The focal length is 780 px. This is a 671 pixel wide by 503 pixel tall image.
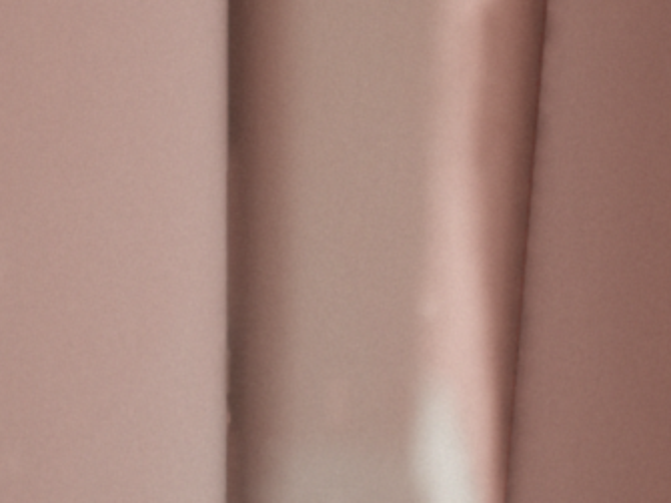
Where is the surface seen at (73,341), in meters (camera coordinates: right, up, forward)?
(-0.025, -0.009, 0.077)

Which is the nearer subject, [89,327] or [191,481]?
[89,327]

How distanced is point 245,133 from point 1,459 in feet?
0.365

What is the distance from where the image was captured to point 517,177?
0.545 feet

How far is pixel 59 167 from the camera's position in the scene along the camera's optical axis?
71mm

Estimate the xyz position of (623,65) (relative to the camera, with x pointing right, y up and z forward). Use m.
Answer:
(0.042, 0.027, 0.112)

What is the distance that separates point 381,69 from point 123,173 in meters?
0.083

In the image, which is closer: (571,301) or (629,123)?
(629,123)

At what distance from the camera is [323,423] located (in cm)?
18.1

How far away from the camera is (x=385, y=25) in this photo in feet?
0.522

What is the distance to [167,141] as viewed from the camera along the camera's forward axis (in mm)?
112

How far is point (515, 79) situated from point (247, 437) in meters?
0.100

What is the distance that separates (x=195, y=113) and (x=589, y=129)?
0.066 meters

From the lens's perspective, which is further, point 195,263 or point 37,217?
point 195,263

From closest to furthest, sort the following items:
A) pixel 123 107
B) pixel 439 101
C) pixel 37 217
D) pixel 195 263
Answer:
pixel 37 217 < pixel 123 107 < pixel 195 263 < pixel 439 101

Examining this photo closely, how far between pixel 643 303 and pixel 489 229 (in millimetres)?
65

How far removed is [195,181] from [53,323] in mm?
64

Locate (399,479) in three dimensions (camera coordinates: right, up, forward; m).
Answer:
(0.015, -0.053, 0.185)

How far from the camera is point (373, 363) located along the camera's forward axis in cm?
17.8

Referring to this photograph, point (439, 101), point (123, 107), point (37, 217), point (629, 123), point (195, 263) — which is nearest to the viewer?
point (37, 217)

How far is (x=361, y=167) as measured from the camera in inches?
6.56

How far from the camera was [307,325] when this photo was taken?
17.6 cm

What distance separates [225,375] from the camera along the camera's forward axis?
0.177 meters
